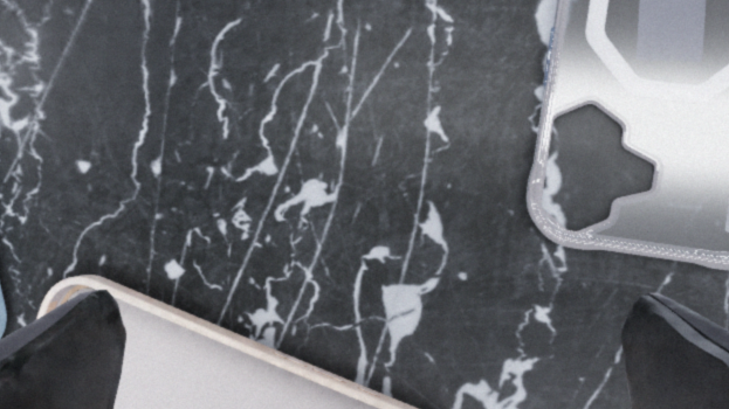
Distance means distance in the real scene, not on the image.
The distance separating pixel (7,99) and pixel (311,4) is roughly 11.5 cm.
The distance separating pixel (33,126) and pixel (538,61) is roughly 17.6 cm.
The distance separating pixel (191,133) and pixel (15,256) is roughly 7.9 cm.
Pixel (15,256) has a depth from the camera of 32.0 cm.
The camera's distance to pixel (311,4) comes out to 30.1 cm.
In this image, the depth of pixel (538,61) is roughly 29.1 cm.
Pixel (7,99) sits 31.8 cm from the camera.
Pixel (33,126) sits 31.7 cm from the camera.
